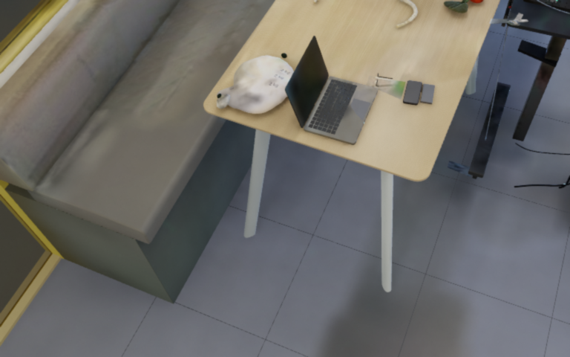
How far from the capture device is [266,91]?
2.25 meters

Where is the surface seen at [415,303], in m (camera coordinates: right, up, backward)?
(0.640, -0.608, -2.868)

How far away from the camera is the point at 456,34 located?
2.41 m

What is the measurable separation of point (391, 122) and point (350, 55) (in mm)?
382

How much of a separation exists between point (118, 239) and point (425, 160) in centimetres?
130.6

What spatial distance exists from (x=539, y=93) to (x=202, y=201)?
1.76 meters

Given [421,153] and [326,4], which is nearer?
[421,153]

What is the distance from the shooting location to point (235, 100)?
7.372 ft

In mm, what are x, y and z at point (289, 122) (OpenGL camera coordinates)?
(15, 211, -2212)

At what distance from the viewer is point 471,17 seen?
246.1cm

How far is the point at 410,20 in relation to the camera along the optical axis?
246.1cm

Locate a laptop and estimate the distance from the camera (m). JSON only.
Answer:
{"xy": [348, 102], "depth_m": 2.232}

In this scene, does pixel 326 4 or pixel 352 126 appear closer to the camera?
pixel 352 126

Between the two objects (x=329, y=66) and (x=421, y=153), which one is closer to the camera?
(x=421, y=153)

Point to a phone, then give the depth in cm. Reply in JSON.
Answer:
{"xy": [414, 88], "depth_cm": 224.6}

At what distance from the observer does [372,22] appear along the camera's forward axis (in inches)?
97.90

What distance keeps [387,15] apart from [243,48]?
2.075 ft

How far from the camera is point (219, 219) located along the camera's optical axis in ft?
10.47

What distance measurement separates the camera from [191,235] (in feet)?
9.55

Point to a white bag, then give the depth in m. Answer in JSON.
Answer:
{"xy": [263, 84], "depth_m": 2.260}
